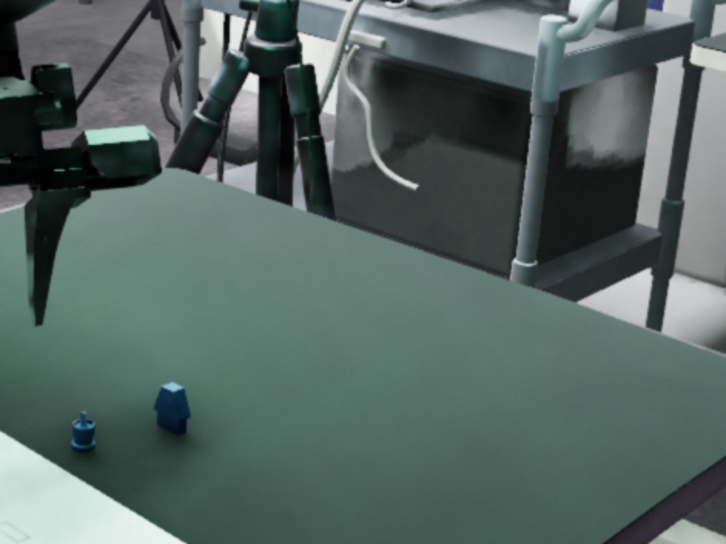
Operator: From this vantage point, how far off is the small blue cylindrical connector near (x=82, y=433)? Use mm.
Robot: 887
Operator: Camera-to-blue small block near (x=170, y=416) range? Use mm.
Robot: 918
Operator: What is the depth value of the spot at (x=147, y=393)? Use mm.
Robot: 968
Operator: If I'm looking through this camera, how far away is the spot at (x=137, y=279)? Use mm.
Robot: 1138
